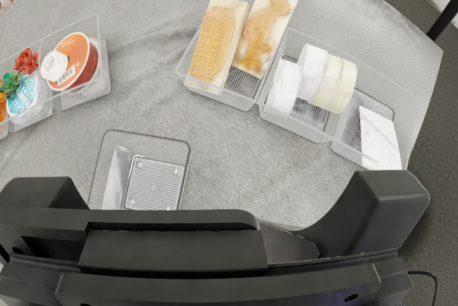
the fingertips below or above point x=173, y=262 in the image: Above
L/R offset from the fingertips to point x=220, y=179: Right by 2 cm
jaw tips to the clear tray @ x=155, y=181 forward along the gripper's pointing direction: 16 cm
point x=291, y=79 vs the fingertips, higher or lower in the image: Higher
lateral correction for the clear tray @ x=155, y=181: Left by 7 cm
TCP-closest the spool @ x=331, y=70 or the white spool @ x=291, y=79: The white spool
